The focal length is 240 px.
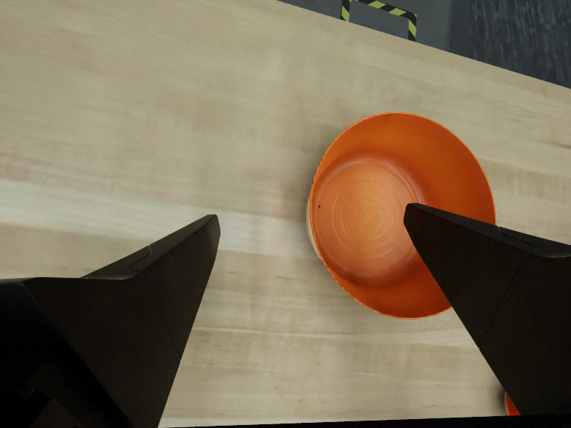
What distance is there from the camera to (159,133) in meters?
0.159

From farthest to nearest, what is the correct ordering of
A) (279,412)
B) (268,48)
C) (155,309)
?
(268,48)
(279,412)
(155,309)

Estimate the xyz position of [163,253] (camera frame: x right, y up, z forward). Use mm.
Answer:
(-36, -12, 70)

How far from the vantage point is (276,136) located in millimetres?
174

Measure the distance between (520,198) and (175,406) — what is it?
1.031 ft

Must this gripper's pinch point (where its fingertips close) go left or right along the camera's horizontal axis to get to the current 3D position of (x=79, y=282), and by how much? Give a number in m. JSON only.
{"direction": "left", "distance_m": 0.051}

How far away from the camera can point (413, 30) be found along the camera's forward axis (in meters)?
1.441

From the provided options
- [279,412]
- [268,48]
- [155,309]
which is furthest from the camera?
[268,48]

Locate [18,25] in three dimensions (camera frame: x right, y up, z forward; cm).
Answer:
(-17.0, 12.0, 15.0)

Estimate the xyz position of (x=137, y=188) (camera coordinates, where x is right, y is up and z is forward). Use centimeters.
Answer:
(-9.7, 1.7, 15.4)

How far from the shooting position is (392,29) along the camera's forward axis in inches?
55.66

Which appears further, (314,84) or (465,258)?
(314,84)

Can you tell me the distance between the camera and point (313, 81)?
0.184 m

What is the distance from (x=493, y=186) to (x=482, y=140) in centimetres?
4.2

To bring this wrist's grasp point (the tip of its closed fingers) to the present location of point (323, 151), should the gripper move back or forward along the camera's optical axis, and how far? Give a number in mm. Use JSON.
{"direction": "forward", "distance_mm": 70}

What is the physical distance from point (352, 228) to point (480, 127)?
0.157 metres

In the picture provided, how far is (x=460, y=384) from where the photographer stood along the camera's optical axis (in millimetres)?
182

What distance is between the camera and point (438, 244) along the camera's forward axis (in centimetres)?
8.7

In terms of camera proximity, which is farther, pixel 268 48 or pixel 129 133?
pixel 268 48

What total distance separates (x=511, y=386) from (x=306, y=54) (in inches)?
8.51

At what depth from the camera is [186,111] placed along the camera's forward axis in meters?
0.164

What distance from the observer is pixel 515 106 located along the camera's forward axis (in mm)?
220

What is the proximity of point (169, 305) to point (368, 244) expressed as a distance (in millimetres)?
143

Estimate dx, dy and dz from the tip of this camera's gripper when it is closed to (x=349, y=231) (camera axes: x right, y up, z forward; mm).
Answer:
(35, -10, 63)

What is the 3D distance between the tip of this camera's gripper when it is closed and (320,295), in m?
0.081

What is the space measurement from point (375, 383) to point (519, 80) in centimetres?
30.0

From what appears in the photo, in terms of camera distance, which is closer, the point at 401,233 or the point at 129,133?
the point at 129,133
